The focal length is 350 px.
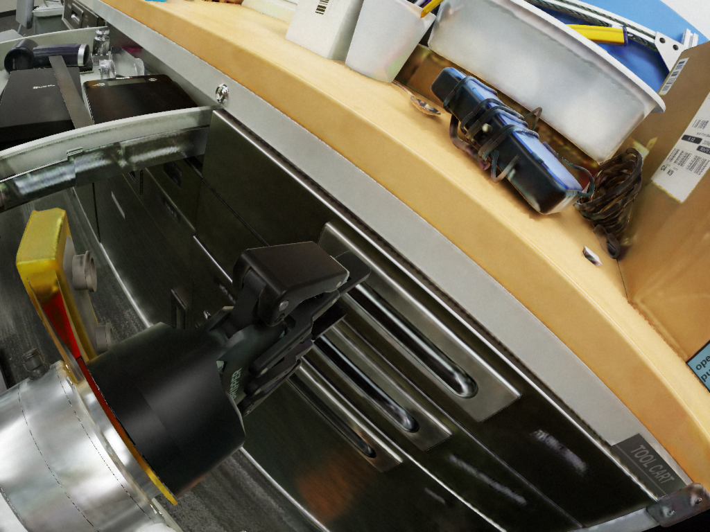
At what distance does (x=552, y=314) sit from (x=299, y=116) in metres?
0.24

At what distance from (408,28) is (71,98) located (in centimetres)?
42.6

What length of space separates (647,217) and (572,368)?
0.17 metres

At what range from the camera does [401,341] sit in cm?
27.6

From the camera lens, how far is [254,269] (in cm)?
13.5

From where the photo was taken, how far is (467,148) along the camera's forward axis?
25.0 cm

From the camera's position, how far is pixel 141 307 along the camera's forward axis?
0.81 m

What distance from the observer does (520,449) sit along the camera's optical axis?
0.799ft

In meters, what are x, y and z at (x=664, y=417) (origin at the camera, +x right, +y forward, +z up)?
(0.220, 0.162, -0.108)

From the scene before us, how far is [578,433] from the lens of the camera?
0.674 feet

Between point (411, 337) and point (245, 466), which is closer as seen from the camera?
point (411, 337)

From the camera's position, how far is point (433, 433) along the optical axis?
29.3 centimetres

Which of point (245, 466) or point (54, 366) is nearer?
point (54, 366)

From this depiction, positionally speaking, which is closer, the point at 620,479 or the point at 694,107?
the point at 620,479

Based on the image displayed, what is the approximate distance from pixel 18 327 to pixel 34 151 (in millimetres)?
1026

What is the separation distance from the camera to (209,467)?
0.415ft

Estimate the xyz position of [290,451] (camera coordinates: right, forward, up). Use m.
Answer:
(-0.111, 0.540, -0.322)
